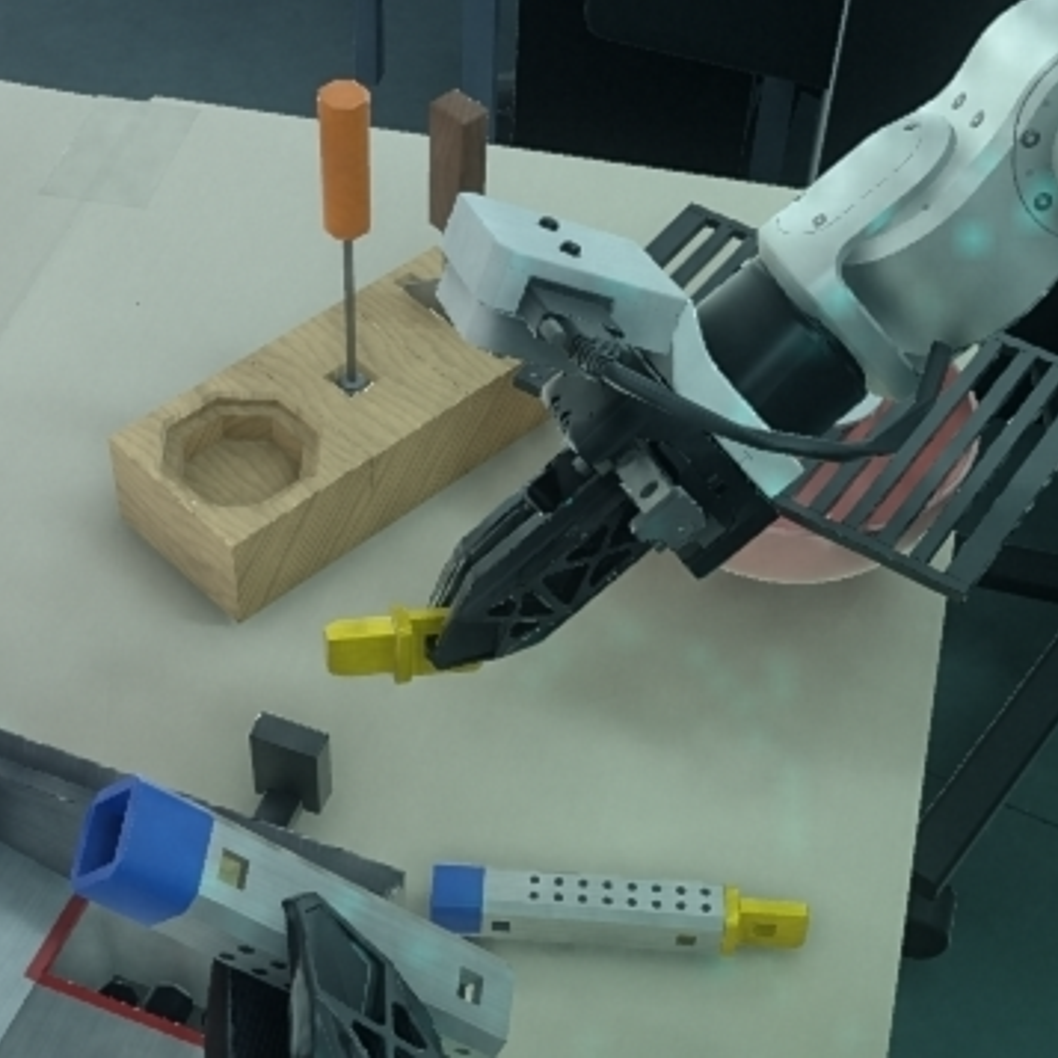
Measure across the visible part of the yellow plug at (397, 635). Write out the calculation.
Physical size ≈ 2.3 cm
Edges: (392, 604), (407, 684)
Size in the image = √((407 - 392)² + (684 - 604)²) = 81 px
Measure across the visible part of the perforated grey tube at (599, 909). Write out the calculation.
Physical size ≈ 9.0 cm
Edges: (430, 897), (725, 919)
Size in the image = √((725 - 430)² + (919 - 897)²) = 296 px
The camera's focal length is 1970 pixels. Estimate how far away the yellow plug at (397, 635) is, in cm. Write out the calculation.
Depth = focal length · physical size / size in the image = 1970 · 2.3 / 81 = 55.9 cm
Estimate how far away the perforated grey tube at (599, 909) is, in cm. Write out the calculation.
Depth = focal length · physical size / size in the image = 1970 · 9.0 / 296 = 59.9 cm
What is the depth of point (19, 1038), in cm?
55.6
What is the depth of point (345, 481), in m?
0.702
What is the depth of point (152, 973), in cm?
59.9
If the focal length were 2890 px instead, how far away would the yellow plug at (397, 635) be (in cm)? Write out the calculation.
Depth = focal length · physical size / size in the image = 2890 · 2.3 / 81 = 82.1 cm
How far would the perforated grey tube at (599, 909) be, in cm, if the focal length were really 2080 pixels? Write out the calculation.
Depth = focal length · physical size / size in the image = 2080 · 9.0 / 296 = 63.2 cm
